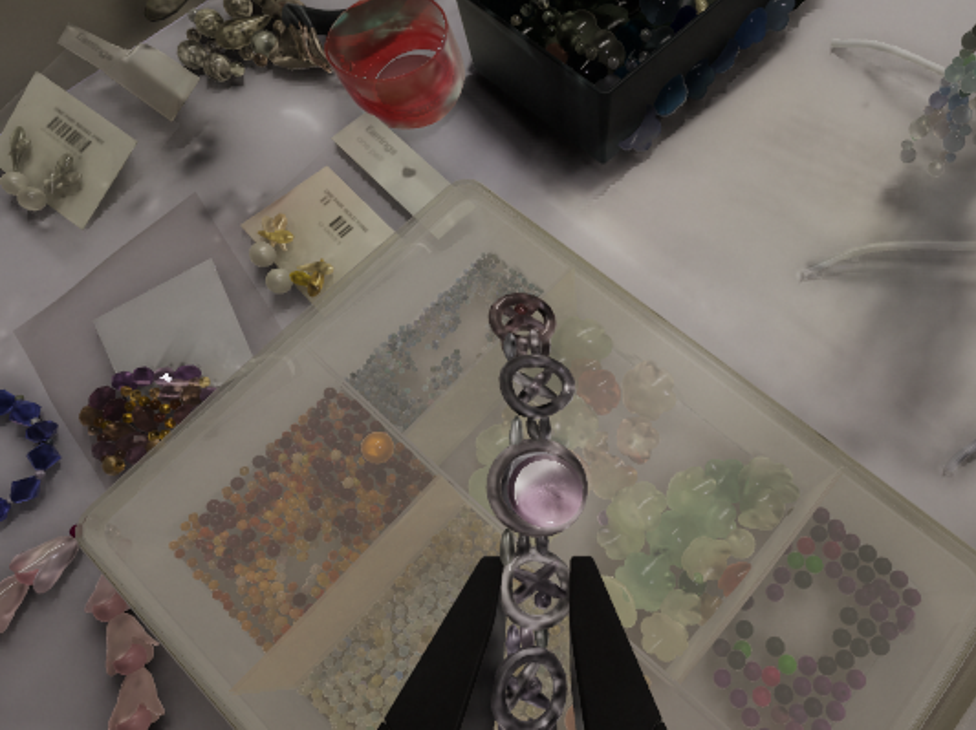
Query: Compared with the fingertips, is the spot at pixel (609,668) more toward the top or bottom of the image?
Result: The spot at pixel (609,668) is closer to the bottom edge than the fingertips.
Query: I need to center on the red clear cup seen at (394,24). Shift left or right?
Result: Left, I think.
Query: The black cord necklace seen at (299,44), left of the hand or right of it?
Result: Left, that's it.
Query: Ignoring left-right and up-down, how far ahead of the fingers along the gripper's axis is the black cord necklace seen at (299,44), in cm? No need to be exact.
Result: Roughly 20 centimeters.
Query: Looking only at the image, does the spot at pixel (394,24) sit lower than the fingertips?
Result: No.
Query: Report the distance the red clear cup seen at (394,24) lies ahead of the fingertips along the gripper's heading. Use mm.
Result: 204 millimeters.
